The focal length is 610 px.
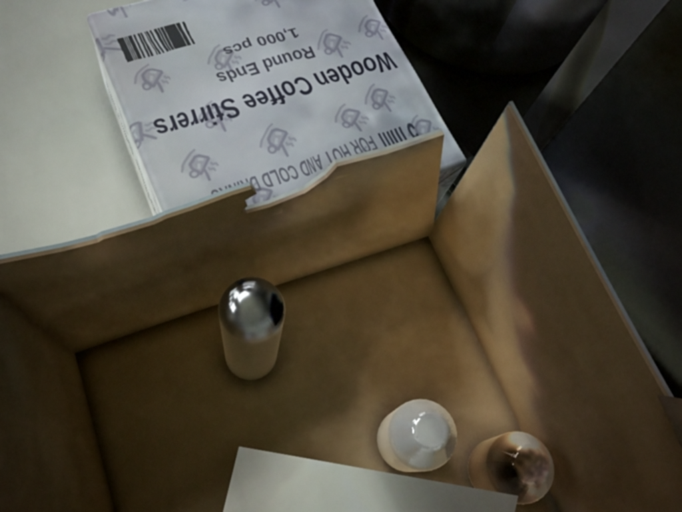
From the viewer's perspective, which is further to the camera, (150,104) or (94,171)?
(94,171)

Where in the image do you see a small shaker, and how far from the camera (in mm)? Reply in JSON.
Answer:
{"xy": [408, 444], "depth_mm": 268}

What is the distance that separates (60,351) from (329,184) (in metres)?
0.145

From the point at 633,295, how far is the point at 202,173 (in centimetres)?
20.8

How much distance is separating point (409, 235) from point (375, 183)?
87 millimetres

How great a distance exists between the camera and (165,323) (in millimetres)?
315

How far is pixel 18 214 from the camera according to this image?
0.328 metres

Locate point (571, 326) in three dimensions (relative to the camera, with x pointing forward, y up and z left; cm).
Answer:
(25.0, -2.9, -9.4)

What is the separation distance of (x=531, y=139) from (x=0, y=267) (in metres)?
0.196

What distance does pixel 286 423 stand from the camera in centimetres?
30.6

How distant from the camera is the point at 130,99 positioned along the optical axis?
0.949ft

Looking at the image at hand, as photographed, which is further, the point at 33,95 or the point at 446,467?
the point at 33,95

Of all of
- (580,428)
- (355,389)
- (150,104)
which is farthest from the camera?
(355,389)

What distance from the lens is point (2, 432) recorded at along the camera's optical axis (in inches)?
7.92

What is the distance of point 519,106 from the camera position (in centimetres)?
38.8

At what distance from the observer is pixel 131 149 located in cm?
32.0

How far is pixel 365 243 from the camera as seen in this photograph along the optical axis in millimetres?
323

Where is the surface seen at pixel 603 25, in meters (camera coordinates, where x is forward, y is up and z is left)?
(0.259, 0.097, -0.111)
